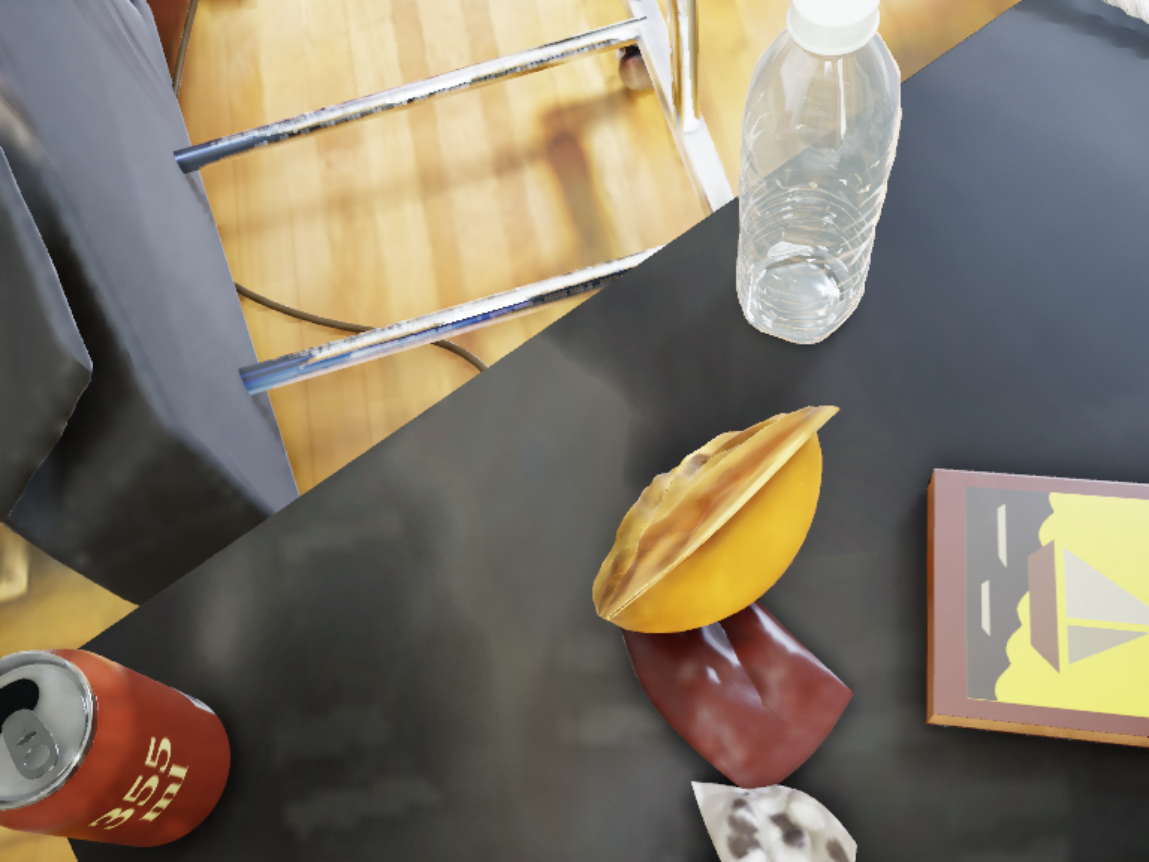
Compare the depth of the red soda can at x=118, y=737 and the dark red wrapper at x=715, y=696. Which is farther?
The dark red wrapper.
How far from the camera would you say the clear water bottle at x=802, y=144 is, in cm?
~41 cm.
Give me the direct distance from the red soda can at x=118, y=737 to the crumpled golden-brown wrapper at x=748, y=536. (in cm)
~24 cm.
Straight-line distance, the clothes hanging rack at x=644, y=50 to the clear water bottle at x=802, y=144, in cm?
~71 cm.
